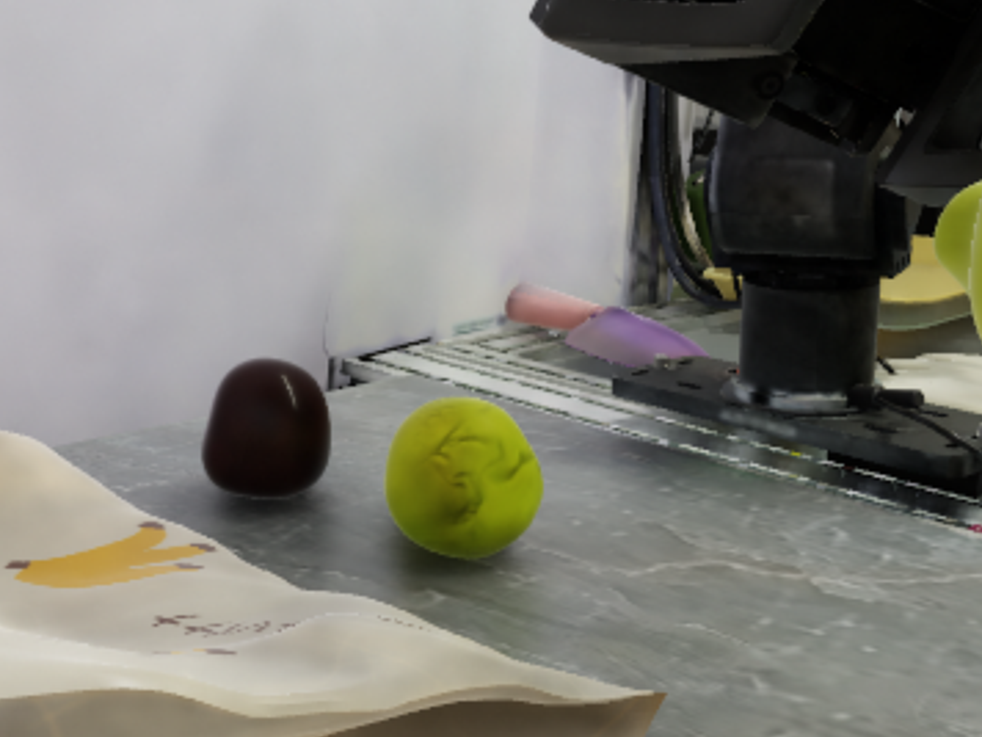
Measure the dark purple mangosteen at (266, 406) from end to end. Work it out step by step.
Real size ≈ 6.2 cm
Opposite edges: (266, 356), (266, 498)
Size in pixels = 498 − 356 = 142 px
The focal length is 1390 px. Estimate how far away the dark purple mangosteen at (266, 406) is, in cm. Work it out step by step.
Depth = focal length × real size / size in pixels = 1390 × 6.2 / 142 = 60.7 cm
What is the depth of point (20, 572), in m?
0.424
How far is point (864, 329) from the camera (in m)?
0.637
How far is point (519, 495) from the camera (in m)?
0.526
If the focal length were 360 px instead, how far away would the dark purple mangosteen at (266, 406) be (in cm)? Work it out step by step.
Depth = focal length × real size / size in pixels = 360 × 6.2 / 142 = 15.7 cm
